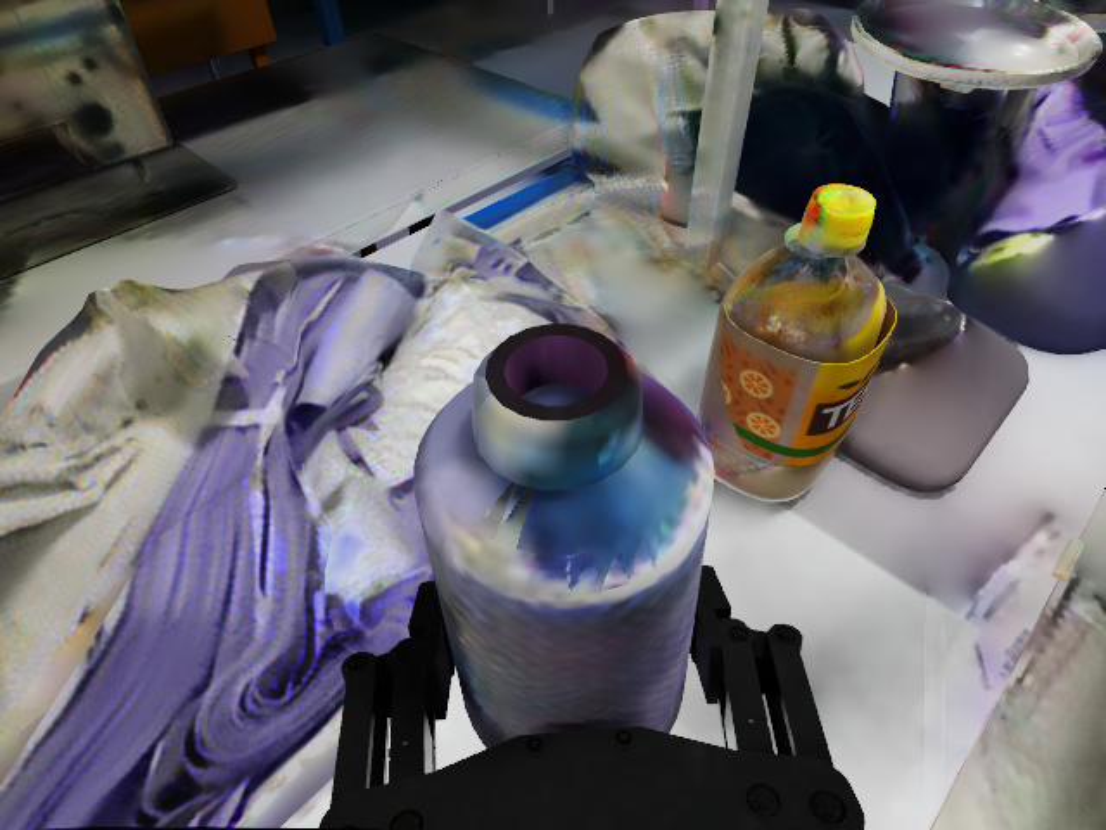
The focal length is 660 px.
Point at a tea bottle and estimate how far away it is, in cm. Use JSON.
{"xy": [780, 331], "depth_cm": 36.3}
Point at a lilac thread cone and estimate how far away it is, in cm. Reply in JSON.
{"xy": [591, 581], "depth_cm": 9.9}
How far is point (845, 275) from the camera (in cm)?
35.9
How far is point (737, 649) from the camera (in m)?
0.14
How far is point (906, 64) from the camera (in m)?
0.34
